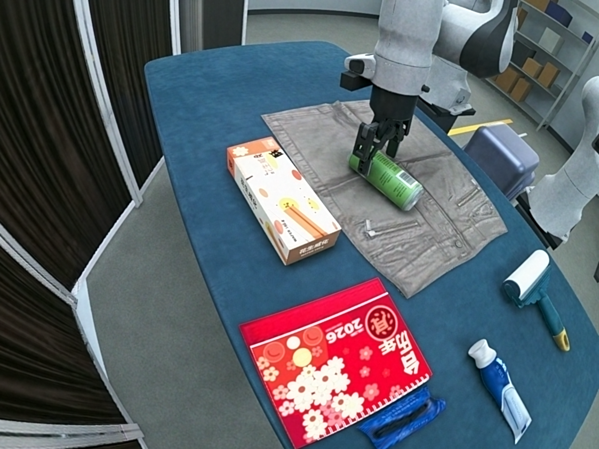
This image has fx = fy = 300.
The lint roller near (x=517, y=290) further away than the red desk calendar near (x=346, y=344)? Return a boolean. True
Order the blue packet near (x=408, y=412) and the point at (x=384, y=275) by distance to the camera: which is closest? The blue packet near (x=408, y=412)
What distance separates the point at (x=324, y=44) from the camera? ~970 mm
